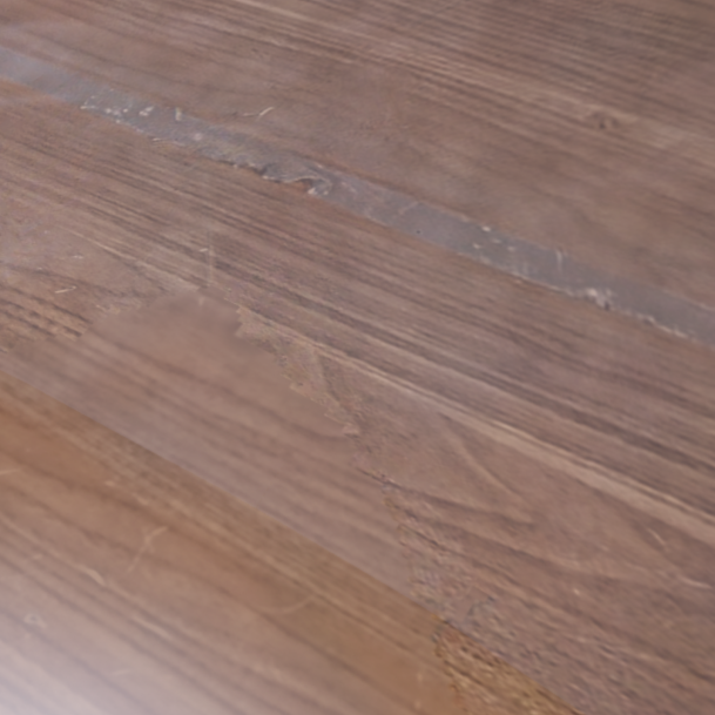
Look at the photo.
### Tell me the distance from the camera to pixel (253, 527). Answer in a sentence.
The camera's distance to pixel (253, 527) comes out to 297 millimeters.

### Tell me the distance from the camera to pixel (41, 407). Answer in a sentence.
The camera's distance to pixel (41, 407) comes out to 339 millimeters.

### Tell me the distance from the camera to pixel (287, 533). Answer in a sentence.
The camera's distance to pixel (287, 533) comes out to 294 millimeters.

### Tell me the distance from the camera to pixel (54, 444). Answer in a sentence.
The camera's distance to pixel (54, 444) comes out to 329 millimeters.

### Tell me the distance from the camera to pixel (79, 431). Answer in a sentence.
The camera's distance to pixel (79, 431) comes out to 330 millimeters.

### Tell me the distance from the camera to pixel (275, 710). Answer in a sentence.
The camera's distance to pixel (275, 710) comes out to 261 millimeters.

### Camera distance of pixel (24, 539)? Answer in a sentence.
The distance from the camera to pixel (24, 539) is 307 millimeters.

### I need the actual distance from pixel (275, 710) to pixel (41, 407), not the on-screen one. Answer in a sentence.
Pixel (41, 407) lies at a distance from pixel (275, 710) of about 155 millimeters.

